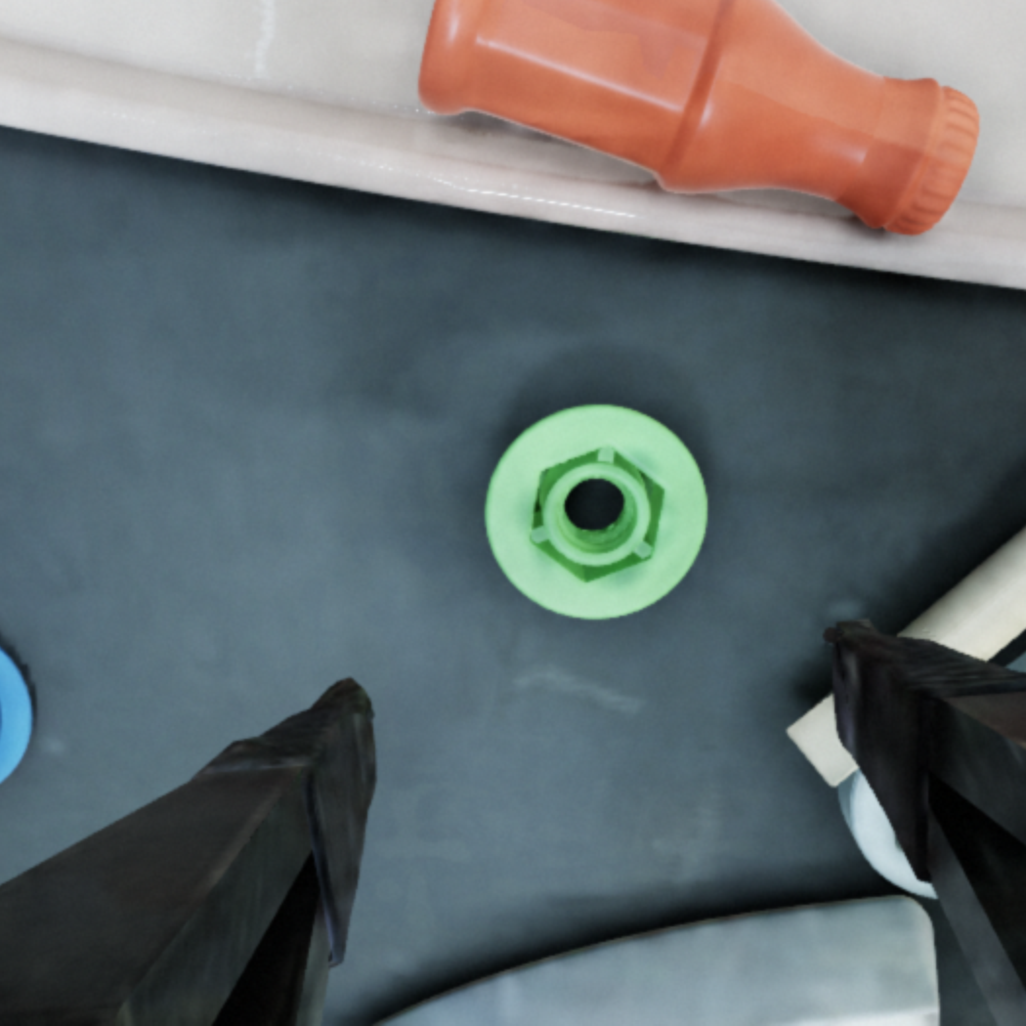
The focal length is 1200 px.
Q1. What's the minimum gripper opening that fits around the green ring shaped toy at column 526, row 550 in cm?
A1. 3.4

Q2. How far is the green ring shaped toy at column 526, row 550 from where the picture was taken in cm?
A2. 18.5

